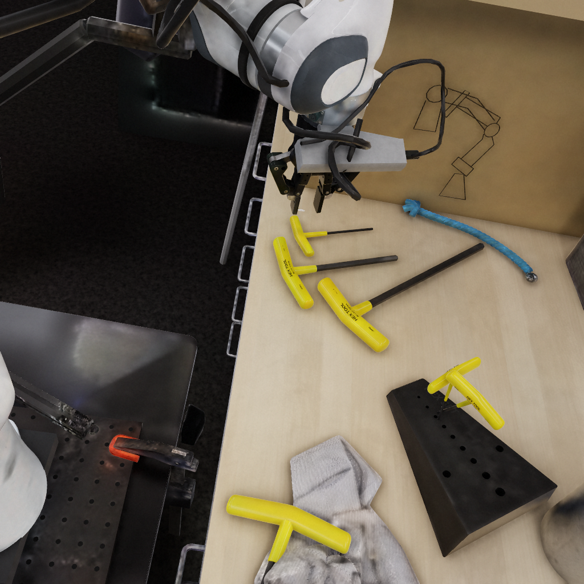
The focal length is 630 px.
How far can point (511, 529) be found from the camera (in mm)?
703

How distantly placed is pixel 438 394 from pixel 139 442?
0.379m

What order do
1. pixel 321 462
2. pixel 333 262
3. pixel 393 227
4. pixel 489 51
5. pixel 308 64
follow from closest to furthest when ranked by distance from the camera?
pixel 308 64 < pixel 321 462 < pixel 489 51 < pixel 333 262 < pixel 393 227

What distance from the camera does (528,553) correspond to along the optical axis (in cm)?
68.9

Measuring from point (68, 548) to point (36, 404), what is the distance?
18.7 centimetres

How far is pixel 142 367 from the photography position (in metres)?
0.899

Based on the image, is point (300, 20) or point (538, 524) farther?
point (538, 524)

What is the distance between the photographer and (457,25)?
2.638 ft

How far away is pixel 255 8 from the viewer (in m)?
0.638

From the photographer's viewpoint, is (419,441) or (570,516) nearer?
(570,516)

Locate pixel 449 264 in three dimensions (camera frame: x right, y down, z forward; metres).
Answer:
(0.239, -0.041, 0.950)

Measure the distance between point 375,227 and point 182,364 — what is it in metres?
0.366

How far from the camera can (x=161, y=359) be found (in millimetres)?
913

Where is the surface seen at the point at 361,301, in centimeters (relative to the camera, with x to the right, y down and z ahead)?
(9.9, 1.4, 88.7)

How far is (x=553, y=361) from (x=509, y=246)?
0.223m

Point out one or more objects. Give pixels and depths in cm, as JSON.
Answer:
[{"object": "small yellow hex key", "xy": [497, 422], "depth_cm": 66.5}, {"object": "black wedge hex key stand", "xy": [483, 476], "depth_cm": 70.8}, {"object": "large yellow hex key", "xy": [257, 509], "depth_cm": 64.9}]

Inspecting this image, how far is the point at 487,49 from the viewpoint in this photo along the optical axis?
82.6cm

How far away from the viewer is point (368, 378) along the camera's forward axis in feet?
2.637
